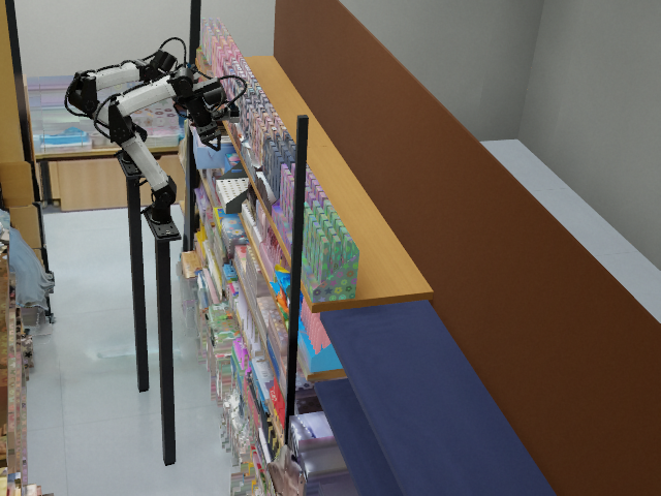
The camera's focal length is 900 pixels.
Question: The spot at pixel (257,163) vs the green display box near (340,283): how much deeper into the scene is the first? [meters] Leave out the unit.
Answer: 0.58

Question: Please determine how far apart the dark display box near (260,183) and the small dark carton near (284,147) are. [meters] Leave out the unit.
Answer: 0.15

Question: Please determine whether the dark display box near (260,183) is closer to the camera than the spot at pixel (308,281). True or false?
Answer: False.

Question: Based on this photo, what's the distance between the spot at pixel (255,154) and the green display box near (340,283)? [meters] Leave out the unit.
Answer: 0.77

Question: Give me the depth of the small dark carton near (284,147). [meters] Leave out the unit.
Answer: 2.63

